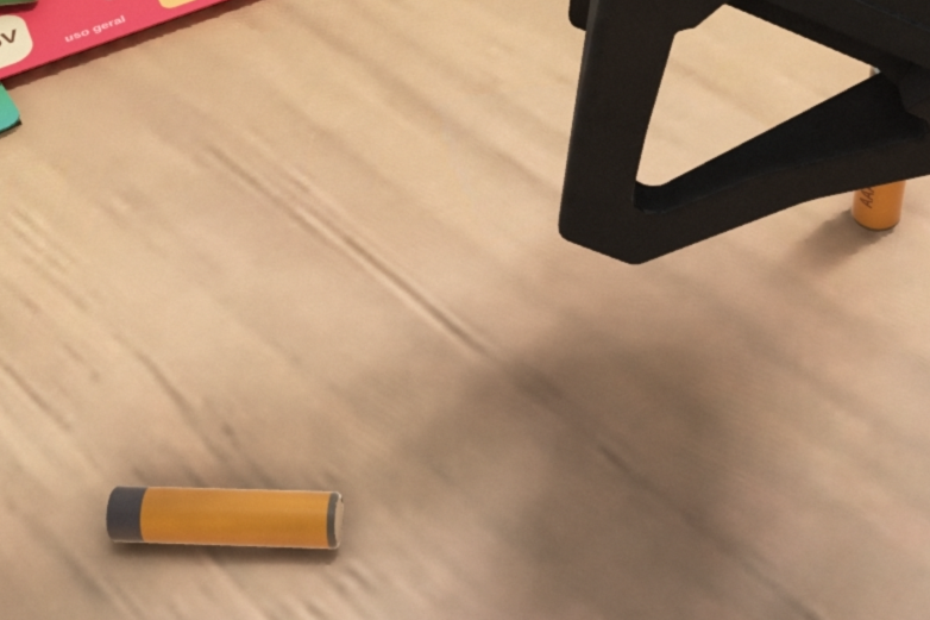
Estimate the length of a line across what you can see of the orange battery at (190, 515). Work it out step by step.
Real size ~ 4.5 cm
Edges: (107, 513), (343, 520)
Size in pixels = sqrt((343 - 107)**2 + (520 - 513)**2) = 236 px
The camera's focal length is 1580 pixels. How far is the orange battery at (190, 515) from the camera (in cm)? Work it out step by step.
Depth = focal length * real size / size in pixels = 1580 * 4.5 / 236 = 30.1 cm
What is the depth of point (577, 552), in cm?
29.1
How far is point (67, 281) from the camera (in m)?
0.353
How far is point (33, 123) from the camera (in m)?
0.392
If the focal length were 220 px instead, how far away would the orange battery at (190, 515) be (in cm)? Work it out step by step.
Depth = focal length * real size / size in pixels = 220 * 4.5 / 236 = 4.2 cm
